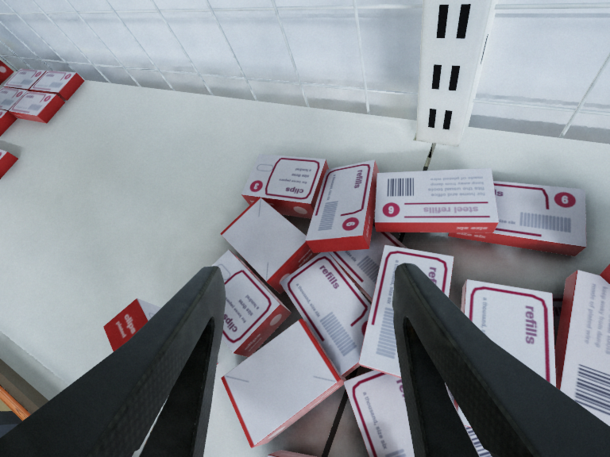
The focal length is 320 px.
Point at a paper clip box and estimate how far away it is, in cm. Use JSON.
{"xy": [287, 359], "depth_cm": 17.0}
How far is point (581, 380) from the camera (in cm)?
13.3
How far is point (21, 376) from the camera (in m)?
0.237
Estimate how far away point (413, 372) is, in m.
0.084
